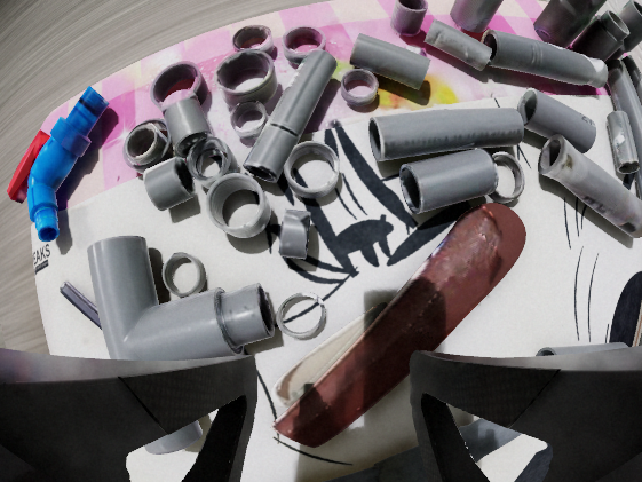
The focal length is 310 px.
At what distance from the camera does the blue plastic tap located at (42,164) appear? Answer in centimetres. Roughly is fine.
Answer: 14 cm
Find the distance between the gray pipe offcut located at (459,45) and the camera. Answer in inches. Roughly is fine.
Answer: 6 in
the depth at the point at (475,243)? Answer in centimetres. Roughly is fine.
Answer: 14 cm
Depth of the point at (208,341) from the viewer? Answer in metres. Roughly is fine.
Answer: 0.12 m
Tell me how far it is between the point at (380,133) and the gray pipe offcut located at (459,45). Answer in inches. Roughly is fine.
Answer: 4 in
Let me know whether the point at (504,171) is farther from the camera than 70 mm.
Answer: yes
